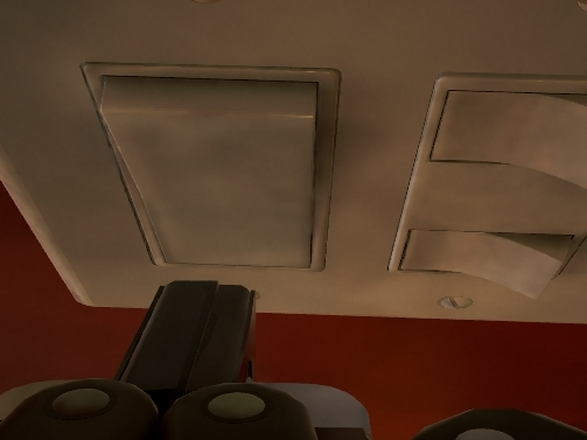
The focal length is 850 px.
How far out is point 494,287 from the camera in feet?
0.565

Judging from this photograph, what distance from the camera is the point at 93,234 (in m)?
0.156

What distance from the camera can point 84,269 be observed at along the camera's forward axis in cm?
17.1

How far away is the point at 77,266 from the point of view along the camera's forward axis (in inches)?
6.70

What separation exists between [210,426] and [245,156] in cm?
6.4

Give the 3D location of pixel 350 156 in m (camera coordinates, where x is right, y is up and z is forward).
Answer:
(0.009, 0.010, 0.128)

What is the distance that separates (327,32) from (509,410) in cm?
5.4

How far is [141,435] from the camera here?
0.205 feet

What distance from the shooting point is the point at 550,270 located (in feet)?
0.492

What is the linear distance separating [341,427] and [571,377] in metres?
0.198

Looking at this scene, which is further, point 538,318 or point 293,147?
point 538,318

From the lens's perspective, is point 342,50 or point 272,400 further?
point 342,50

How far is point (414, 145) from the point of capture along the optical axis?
0.124 metres

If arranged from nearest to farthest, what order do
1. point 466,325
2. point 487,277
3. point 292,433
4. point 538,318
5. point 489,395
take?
1. point 292,433
2. point 487,277
3. point 538,318
4. point 466,325
5. point 489,395

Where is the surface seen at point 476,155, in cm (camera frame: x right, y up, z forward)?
(2.7, 1.0, 12.6)

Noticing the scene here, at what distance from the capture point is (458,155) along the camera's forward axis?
0.126 metres
